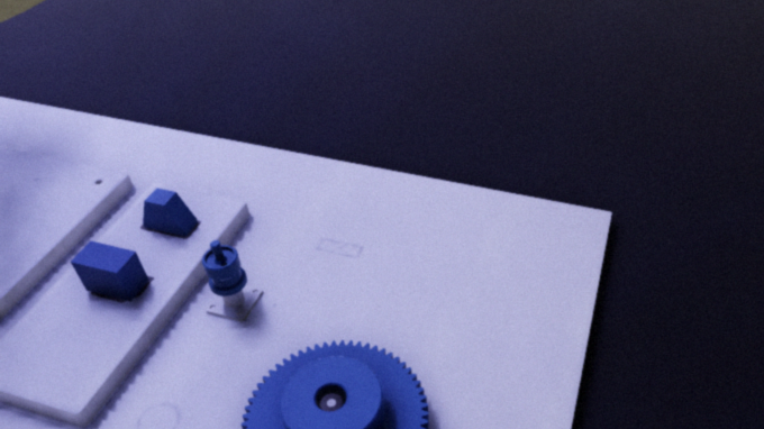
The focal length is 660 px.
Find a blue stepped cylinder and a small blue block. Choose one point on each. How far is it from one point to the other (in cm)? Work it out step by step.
Blue stepped cylinder: pixel (228, 268), depth: about 24.8 cm
Small blue block: pixel (163, 208), depth: about 27.6 cm
Offset in the image plane: about 4.4 cm
Depth offset = 27.6 - 24.8 = 2.8 cm
Straight-line distance = sqrt(offset in the image plane^2 + depth offset^2) = sqrt(4.4^2 + 2.8^2) = 5.2 cm
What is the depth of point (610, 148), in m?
0.351
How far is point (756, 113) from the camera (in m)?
0.373
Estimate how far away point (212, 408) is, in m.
0.234
